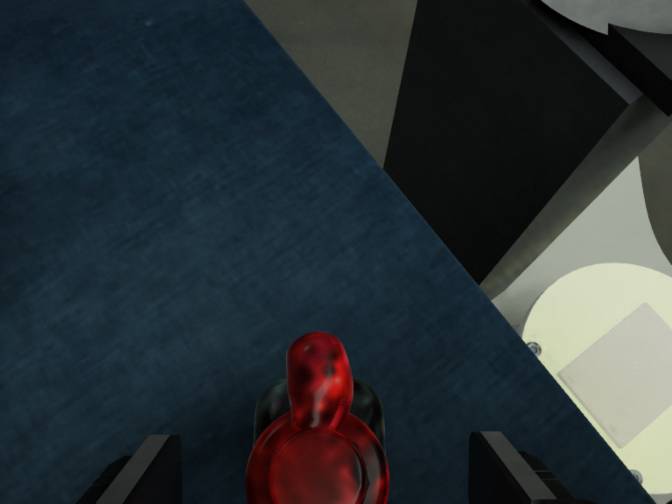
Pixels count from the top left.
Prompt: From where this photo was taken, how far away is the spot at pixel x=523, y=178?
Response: 36.8 centimetres

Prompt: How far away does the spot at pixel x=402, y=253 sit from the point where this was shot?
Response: 23.4 centimetres

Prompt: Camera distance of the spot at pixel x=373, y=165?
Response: 24.9 centimetres

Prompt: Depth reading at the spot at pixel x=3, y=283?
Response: 22.5 centimetres

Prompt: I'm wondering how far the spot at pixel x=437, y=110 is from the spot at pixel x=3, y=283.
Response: 29.3 centimetres

